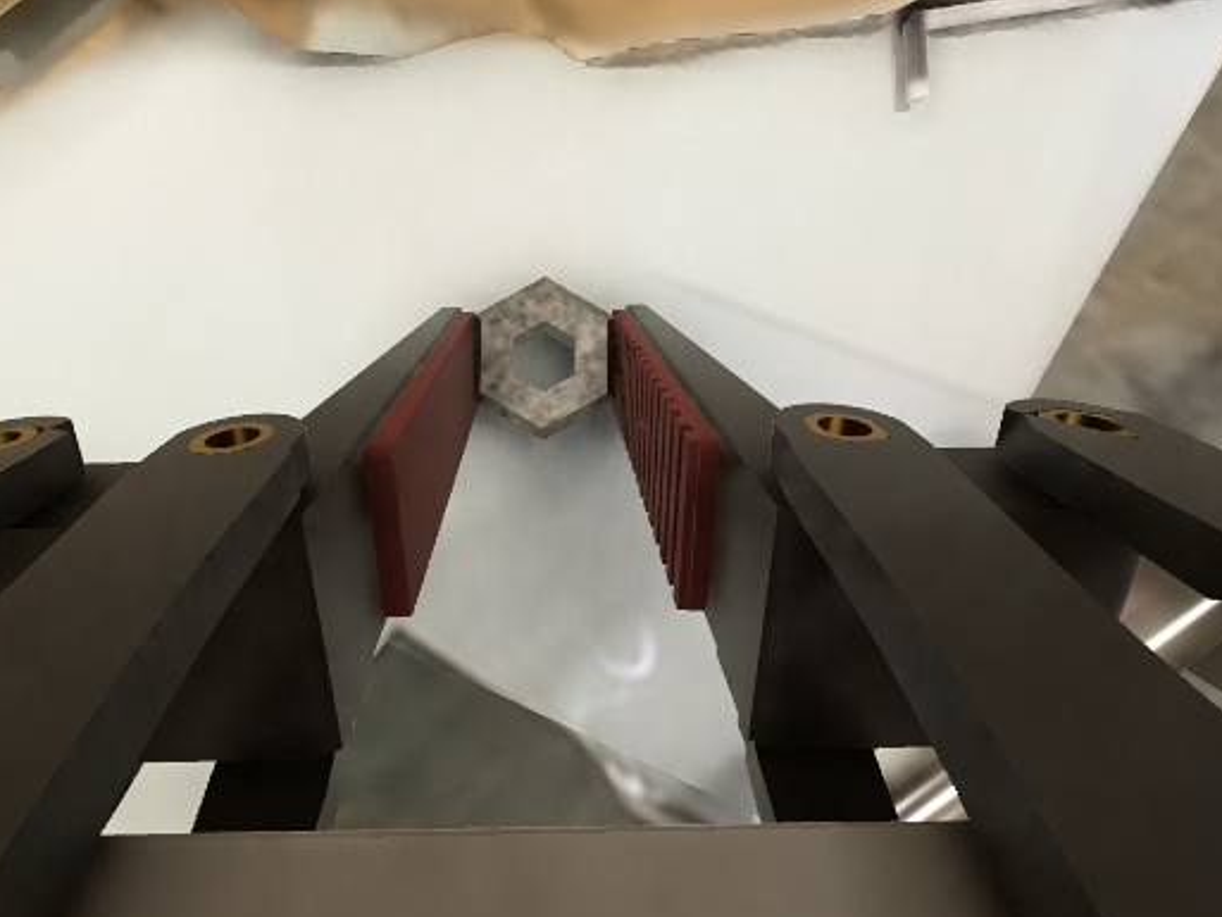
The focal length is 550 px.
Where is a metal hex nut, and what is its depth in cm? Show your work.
Pixel: (544, 410)
Opposite edges: (545, 276), (545, 440)
Apparent size = 440 - 276 = 164 px
True size ≈ 3.4 cm
Depth = focal length * true size / apparent size = 550 * 3.4 / 164 = 11.4 cm
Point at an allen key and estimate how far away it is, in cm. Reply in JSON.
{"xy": [927, 17], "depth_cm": 13.1}
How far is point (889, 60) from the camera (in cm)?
13.7
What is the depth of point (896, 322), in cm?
13.1
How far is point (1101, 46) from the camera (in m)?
0.14
